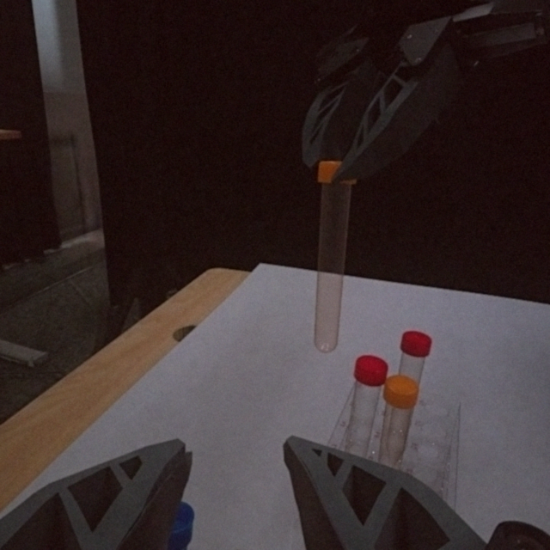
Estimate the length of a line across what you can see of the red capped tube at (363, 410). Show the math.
Physical size ≈ 1.6 cm
Edges: (351, 408), (375, 413)
Size in the image = √((375 − 351)² + (413 − 408)²) = 25 px
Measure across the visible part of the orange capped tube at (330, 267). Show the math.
Physical size ≈ 1.5 cm
Edges: (318, 266), (343, 268)
Size in the image = √((343 − 318)² + (268 − 266)²) = 25 px
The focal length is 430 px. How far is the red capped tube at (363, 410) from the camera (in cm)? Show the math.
Depth = focal length × physical size / size in the image = 430 × 1.6 / 25 = 27.5 cm
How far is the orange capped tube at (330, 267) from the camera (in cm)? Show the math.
Depth = focal length × physical size / size in the image = 430 × 1.5 / 25 = 25.8 cm
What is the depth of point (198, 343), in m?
0.527
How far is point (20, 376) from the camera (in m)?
1.435
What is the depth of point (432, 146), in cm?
131.1
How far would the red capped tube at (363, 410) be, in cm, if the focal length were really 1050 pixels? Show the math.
Depth = focal length × physical size / size in the image = 1050 × 1.6 / 25 = 67.2 cm
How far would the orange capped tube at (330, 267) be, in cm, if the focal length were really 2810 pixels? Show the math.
Depth = focal length × physical size / size in the image = 2810 × 1.5 / 25 = 168.6 cm
